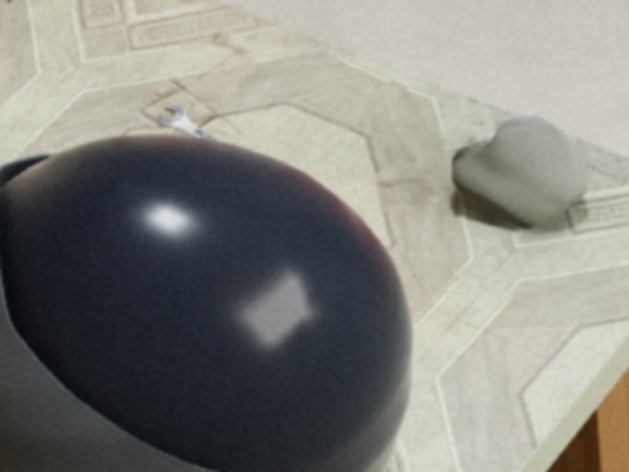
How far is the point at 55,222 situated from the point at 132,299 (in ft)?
0.212

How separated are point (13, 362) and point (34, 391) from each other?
0.064 feet

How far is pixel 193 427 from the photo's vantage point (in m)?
2.037

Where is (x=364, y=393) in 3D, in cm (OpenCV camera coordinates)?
(2.8, 8.8, 208.4)

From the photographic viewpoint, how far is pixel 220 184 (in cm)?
206.1

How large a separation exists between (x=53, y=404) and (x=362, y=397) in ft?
0.578

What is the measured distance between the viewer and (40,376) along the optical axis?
79.88 inches

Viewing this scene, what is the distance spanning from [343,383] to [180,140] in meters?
0.165

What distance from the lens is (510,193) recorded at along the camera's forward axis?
93.39 inches

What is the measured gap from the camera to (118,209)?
6.696ft

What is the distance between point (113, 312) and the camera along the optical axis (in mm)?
2025

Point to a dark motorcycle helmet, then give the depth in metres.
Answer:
(214, 427), 2.039 metres

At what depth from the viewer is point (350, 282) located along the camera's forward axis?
6.809ft

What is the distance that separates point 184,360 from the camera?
6.650 feet

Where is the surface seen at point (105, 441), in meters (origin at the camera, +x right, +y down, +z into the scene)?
(-0.113, 0.112, 2.035)
